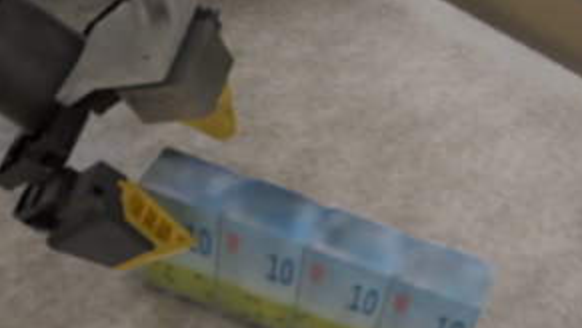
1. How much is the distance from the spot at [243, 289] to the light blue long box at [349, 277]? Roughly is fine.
8cm.
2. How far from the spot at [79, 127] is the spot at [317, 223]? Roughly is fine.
14cm.
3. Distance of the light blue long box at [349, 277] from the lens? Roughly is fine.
44cm.
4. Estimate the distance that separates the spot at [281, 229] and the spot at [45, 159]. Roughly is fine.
12cm.
